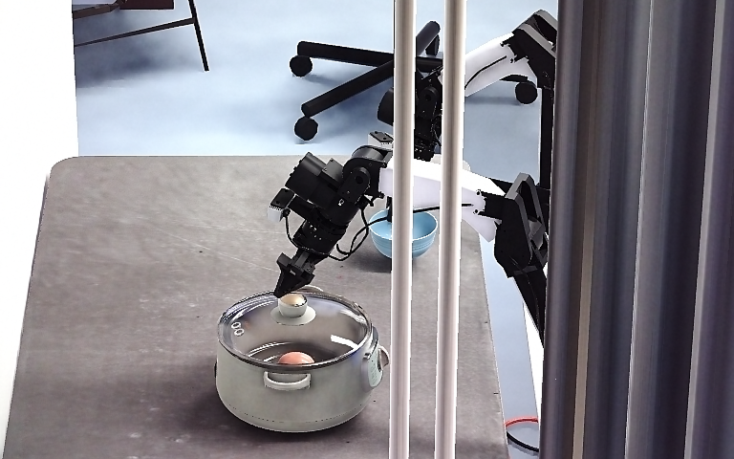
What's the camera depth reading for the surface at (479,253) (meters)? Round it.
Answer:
4.9
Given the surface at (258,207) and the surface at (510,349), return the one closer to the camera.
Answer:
surface at (258,207)
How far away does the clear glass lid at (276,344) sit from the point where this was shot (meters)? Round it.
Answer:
4.3
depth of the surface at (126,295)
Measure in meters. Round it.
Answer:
4.7
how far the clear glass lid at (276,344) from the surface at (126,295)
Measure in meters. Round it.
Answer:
0.5
